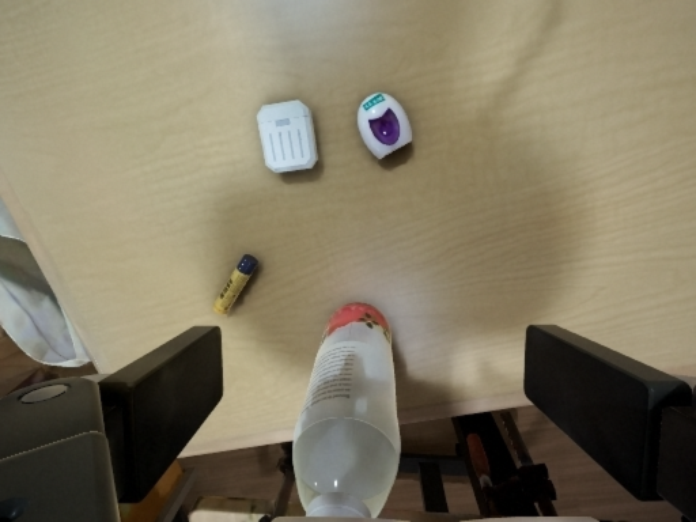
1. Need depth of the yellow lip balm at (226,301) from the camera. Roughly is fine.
31 centimeters
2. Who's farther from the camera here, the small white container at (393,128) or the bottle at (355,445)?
the small white container
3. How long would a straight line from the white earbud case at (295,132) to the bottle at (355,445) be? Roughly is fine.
23 centimeters
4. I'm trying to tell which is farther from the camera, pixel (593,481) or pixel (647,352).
pixel (593,481)
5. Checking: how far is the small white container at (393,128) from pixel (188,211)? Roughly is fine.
21 centimeters
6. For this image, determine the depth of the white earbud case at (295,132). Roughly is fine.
26 centimeters
